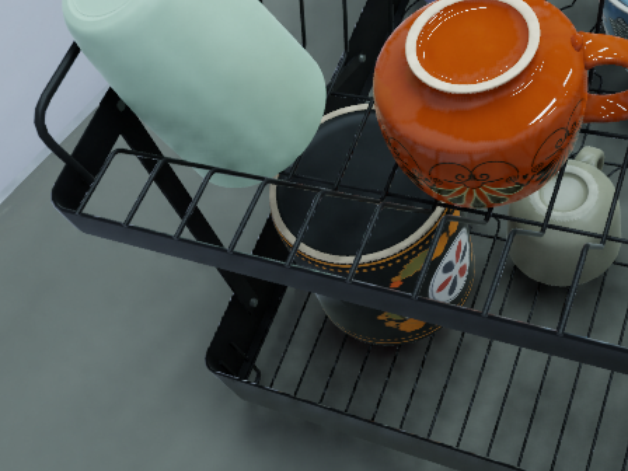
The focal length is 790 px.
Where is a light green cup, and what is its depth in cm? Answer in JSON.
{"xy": [142, 37], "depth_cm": 28.8}
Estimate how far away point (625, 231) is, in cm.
51.5
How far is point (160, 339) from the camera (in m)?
0.569
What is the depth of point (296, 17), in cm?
68.1
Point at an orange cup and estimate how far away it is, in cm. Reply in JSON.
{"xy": [502, 56], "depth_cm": 28.5}
